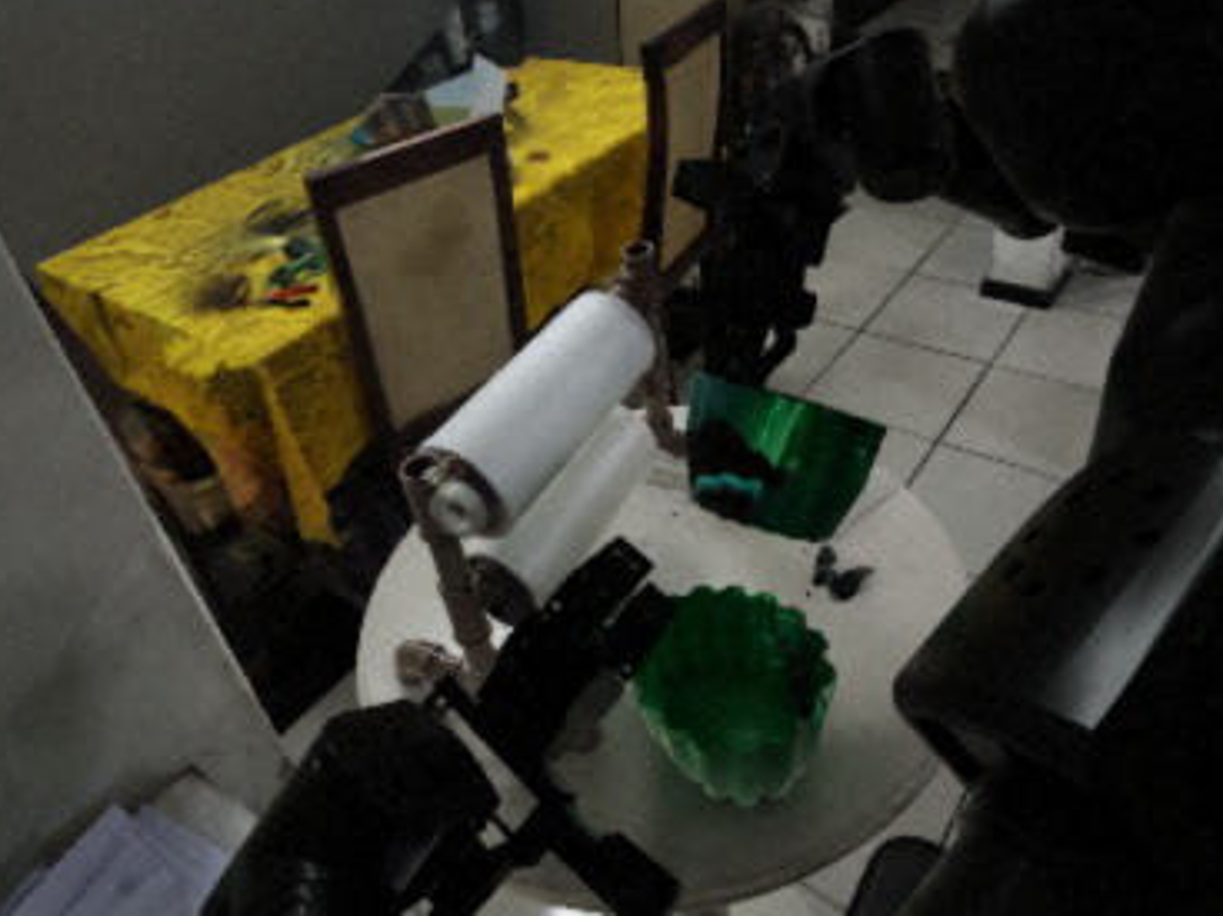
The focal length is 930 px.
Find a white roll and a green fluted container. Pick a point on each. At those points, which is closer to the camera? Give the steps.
White roll: pixel (518, 454), depth ≈ 73.5 cm
Green fluted container: pixel (711, 704), depth ≈ 80.9 cm
Depths: 73.5 < 80.9
Closer to the camera: white roll
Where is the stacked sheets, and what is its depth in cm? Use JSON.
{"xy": [154, 851], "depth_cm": 61.0}
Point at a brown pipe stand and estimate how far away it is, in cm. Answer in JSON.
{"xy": [458, 577], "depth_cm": 73.3}
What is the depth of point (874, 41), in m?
0.756
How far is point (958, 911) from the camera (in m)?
0.242
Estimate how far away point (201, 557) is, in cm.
183.8
